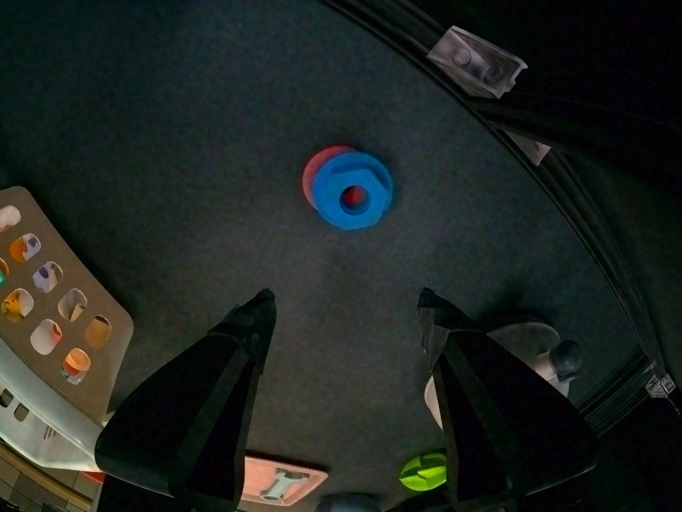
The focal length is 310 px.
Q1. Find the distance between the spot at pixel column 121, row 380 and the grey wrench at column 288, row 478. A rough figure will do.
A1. Around 0.24 m.

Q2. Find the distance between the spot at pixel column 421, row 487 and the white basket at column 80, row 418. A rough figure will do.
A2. Around 0.37 m.

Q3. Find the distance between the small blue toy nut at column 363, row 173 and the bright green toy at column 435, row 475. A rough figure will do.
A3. Around 0.35 m.

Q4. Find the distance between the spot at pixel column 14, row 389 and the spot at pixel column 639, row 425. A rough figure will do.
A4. Around 0.76 m.

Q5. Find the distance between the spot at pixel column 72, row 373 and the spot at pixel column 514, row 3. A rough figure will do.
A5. Around 0.39 m.

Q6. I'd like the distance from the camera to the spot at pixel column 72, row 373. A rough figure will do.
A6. Around 0.21 m.

